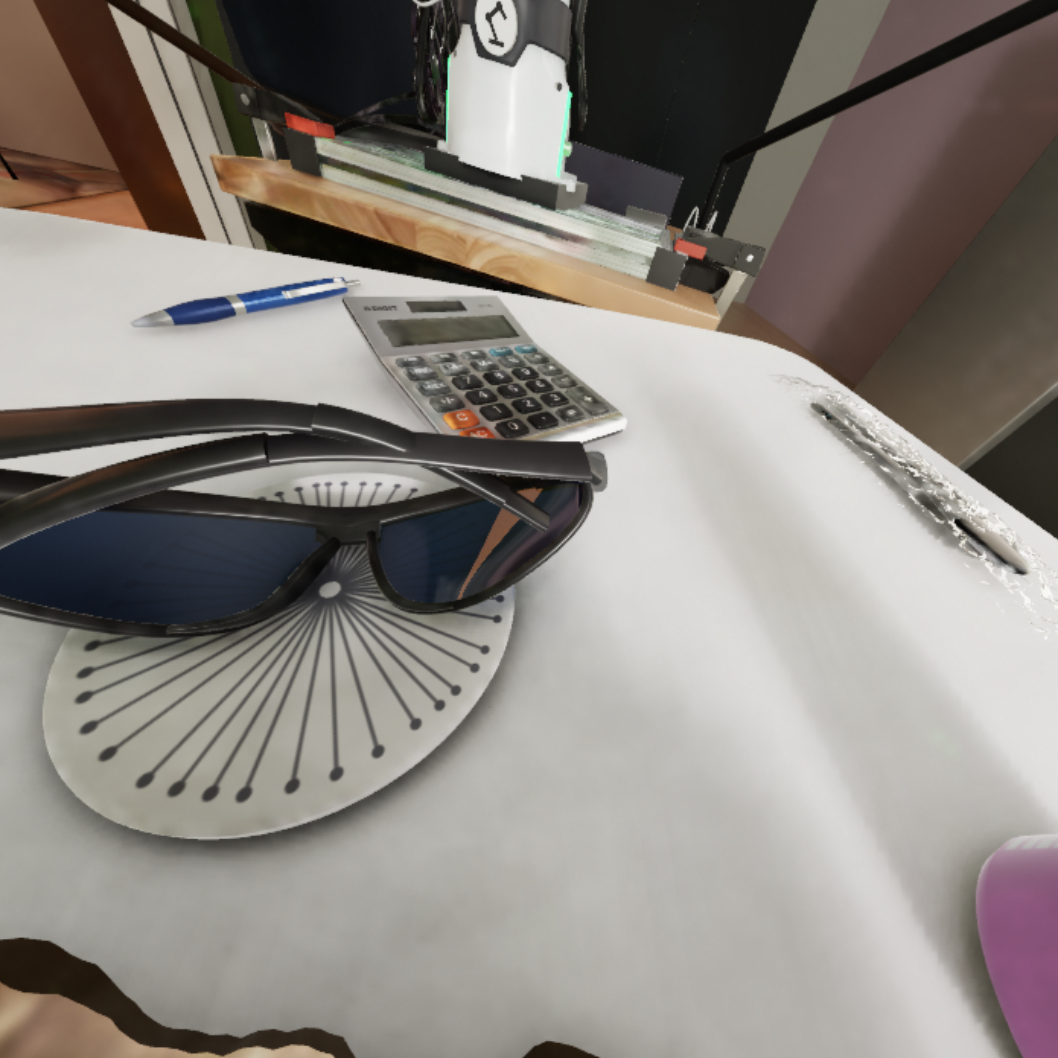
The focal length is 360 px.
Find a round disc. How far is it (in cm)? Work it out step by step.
Position in the image: (353, 708)
Edge pixels: (266, 619), (325, 815)
Size in the image = sqrt((325 - 266)^2 + (815 - 619)^2) = 205 px
Real size ≈ 4.9 cm
Distance from the camera = focal length * real size / size in the image = 360 * 4.9 / 205 = 8.6 cm
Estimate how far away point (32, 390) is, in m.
0.143
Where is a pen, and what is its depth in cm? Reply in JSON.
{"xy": [172, 317], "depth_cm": 19.0}
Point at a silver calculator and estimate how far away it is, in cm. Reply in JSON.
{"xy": [422, 343], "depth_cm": 19.9}
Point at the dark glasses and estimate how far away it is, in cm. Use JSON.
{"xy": [113, 565], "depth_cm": 8.3}
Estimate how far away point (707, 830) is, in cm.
8.8
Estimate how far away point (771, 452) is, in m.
0.231
